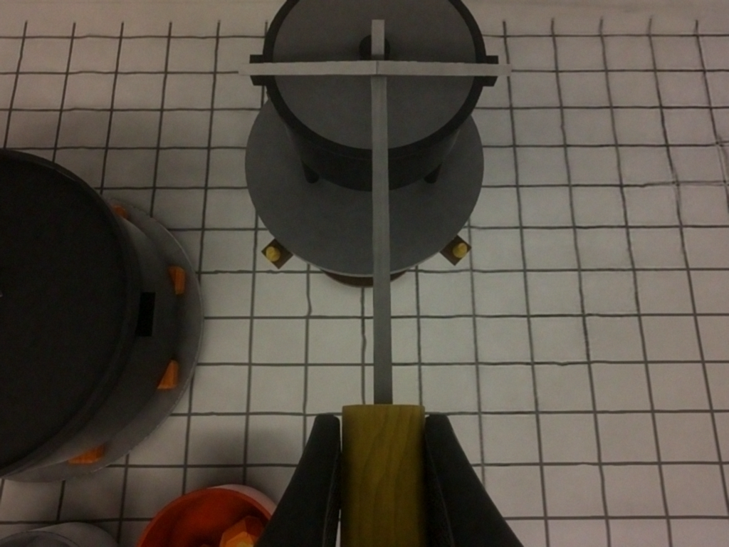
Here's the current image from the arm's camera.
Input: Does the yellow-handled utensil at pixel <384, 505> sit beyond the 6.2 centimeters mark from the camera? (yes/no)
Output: Yes
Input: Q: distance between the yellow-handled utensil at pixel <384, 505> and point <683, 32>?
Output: Approximately 55.8 centimeters
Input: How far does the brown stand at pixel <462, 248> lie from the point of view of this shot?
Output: Approximately 28.2 centimeters
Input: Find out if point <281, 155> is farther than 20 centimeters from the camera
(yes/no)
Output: Yes
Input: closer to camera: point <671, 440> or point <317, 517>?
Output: Point <317, 517>
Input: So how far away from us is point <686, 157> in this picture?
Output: Approximately 44.0 centimeters
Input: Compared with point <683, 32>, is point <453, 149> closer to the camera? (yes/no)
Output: Yes
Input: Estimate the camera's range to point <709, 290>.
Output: Approximately 41.1 centimeters
